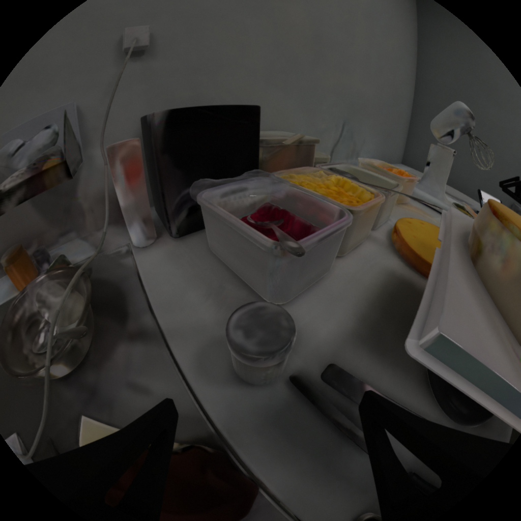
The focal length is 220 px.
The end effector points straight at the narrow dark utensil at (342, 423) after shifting 8 cm right and 11 cm down.
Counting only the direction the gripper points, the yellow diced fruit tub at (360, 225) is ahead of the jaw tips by 29 cm.
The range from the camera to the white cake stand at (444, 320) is 9 cm.
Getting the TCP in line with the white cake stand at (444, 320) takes 10 cm right and 3 cm up.
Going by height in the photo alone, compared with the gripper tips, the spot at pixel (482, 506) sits lower.
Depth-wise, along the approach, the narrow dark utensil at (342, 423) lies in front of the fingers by 5 cm.
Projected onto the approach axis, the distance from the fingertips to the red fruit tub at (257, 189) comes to 27 cm.
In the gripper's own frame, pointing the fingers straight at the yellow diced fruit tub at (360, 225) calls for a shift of 17 cm right and 6 cm up.
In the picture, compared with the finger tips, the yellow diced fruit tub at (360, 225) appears higher.
